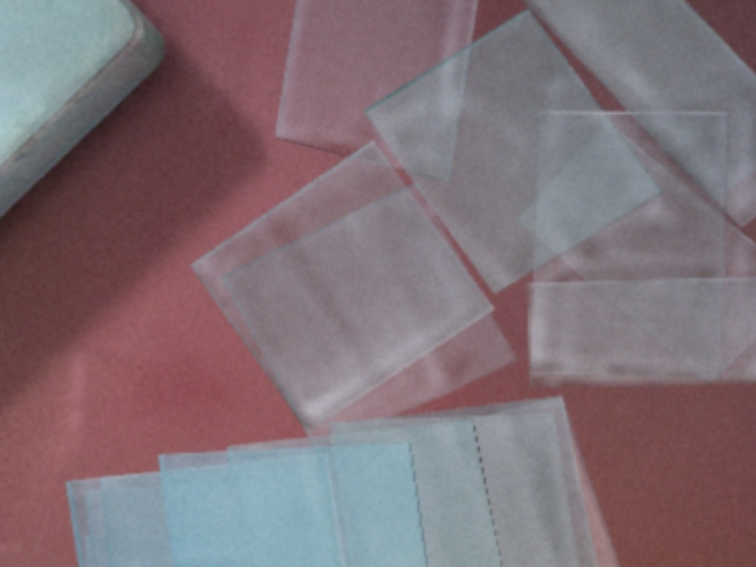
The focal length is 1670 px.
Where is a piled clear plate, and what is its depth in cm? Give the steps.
Pixel: (447, 148)
Edge pixels: (429, 203), (587, 90)
Size in pixels = sqrt((587 - 429)**2 + (203 - 90)**2) = 194 px
Real size ~ 4.4 cm
Distance = focal length * real size / size in pixels = 1670 * 4.4 / 194 = 37.9 cm
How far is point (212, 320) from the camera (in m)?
0.40
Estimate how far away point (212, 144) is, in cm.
40.0
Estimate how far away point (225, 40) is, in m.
0.40
